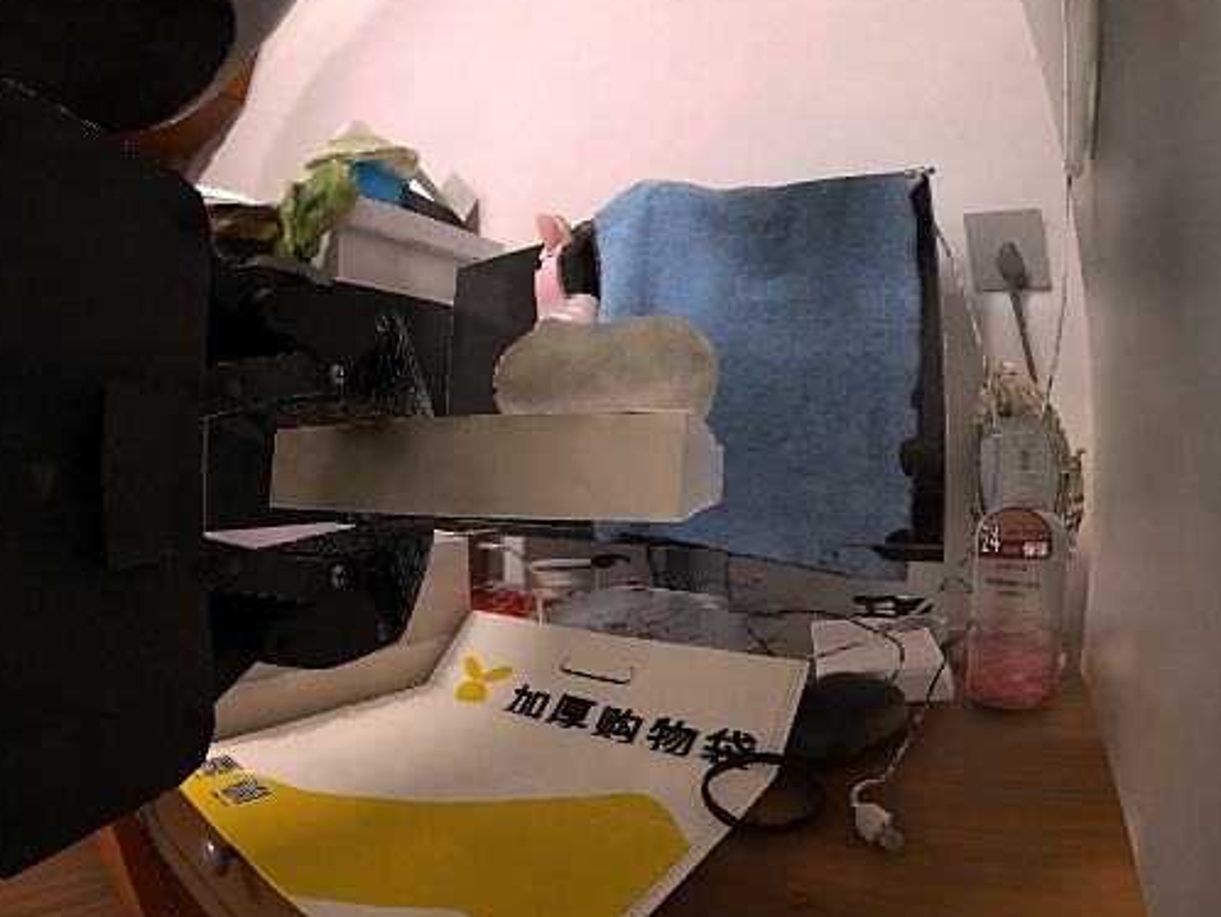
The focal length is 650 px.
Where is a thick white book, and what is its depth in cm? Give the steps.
Position in the image: (393, 471)
Opposite edges: (497, 414), (497, 516)
Span in the image = 516 - 414 = 102 px
Physical span: about 2.5 cm
Depth = focal length * physical span / span in the image = 650 * 2.5 / 102 = 15.9 cm
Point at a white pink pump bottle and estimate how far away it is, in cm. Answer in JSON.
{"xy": [1016, 550], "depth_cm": 36.7}
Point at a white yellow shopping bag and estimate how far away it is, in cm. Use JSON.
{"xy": [530, 756], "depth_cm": 33.6}
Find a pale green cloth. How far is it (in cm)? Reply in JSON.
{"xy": [395, 163], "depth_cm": 73.3}
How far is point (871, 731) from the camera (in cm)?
33.6
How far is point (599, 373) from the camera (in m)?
0.18
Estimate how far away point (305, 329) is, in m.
0.11
